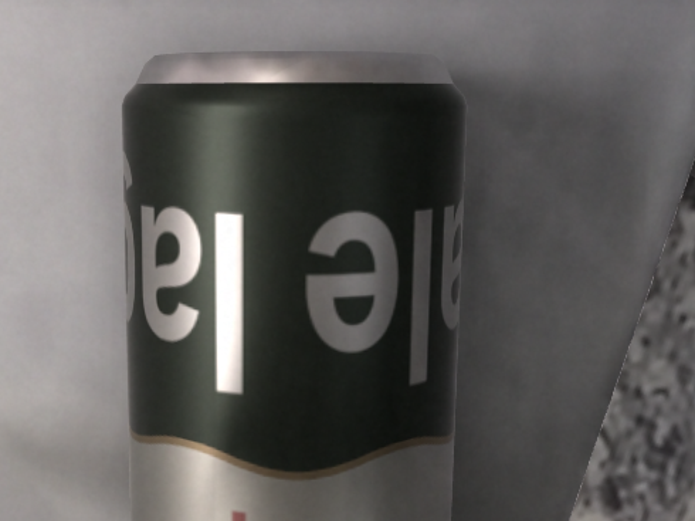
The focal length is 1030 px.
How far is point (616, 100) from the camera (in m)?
0.194
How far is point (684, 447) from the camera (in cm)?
105.9
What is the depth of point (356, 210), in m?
0.148
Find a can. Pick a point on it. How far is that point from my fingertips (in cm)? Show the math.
Where the fingertips would meet: pixel (304, 466), depth: about 12.4 cm
Can: pixel (282, 442), depth: about 15.3 cm
Forward = object depth - fingertip depth = 15.3 - 12.4 = 2.9 cm
Right of the fingertips: about -0.1 cm
Down from the fingertips: about 0.2 cm
Distance = sqrt(forward^2 + right^2 + down^2) = sqrt(2.9^2 + (-0.1)^2 + 0.2^2) = 2.9 cm
